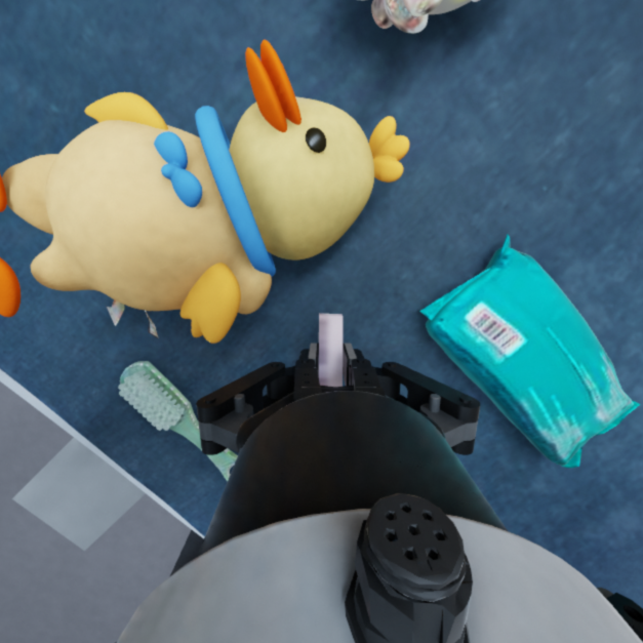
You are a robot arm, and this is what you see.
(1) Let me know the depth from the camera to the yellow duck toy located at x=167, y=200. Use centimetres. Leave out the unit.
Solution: 13.4
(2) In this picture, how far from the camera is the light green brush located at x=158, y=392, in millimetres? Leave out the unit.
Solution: 241
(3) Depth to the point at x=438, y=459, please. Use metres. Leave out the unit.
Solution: 0.062
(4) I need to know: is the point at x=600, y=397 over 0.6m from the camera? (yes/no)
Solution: no
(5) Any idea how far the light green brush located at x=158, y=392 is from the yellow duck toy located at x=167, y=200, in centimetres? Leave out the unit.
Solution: 17.5
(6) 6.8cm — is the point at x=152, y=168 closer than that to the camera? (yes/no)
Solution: no
